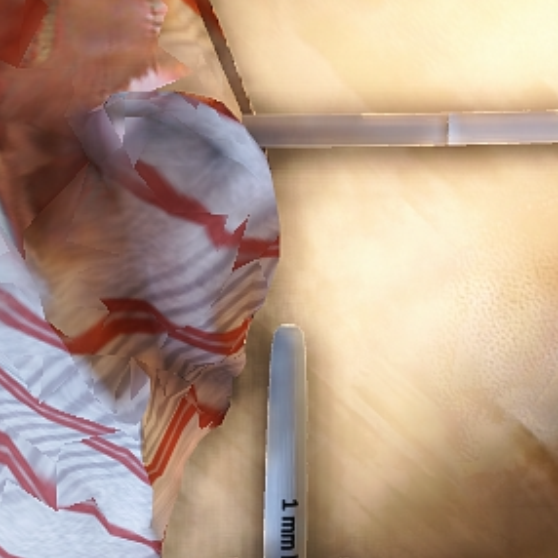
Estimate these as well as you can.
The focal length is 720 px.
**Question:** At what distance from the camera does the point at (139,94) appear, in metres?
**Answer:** 0.15 metres.

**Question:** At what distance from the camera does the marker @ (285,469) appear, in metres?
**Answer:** 0.18 metres.

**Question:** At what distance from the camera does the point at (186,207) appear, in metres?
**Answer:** 0.17 metres.

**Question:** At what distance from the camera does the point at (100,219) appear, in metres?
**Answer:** 0.16 metres.

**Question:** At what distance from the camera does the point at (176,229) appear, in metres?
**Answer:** 0.16 metres.

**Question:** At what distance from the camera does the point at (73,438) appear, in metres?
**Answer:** 0.17 metres.

